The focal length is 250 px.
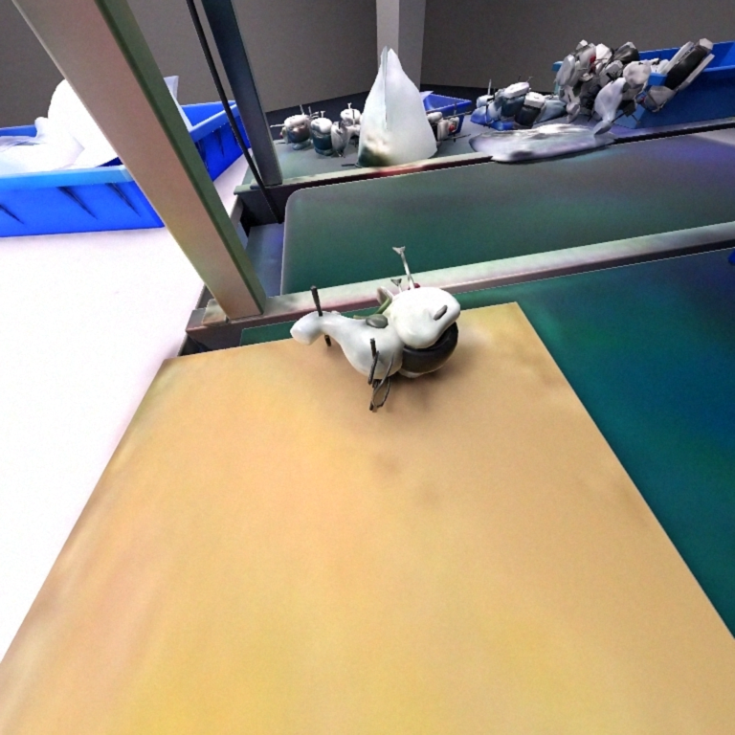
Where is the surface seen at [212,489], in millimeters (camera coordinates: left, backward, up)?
(103, -167, -81)

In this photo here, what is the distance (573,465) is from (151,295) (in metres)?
0.46

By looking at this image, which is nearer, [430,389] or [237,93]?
[430,389]

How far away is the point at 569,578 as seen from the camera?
131 millimetres

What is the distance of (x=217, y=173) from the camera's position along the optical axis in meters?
0.57

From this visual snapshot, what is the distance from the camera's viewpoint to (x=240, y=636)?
125 mm

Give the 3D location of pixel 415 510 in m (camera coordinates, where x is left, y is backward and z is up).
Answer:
(-0.029, -0.153, -0.087)

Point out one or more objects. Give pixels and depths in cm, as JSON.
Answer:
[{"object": "toy", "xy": [402, 339], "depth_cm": 17.0}]

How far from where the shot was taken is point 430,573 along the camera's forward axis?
0.14 metres

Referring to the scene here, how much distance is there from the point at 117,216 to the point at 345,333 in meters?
0.51

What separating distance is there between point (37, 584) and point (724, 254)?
0.68 m

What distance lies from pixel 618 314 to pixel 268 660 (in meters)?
0.37

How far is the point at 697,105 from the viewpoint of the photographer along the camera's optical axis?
0.56m

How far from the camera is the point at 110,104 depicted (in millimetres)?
139

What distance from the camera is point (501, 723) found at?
0.10 metres

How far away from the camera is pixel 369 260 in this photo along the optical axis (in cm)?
33.5

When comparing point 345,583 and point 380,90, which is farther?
point 380,90

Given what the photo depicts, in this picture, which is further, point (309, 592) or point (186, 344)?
point (186, 344)
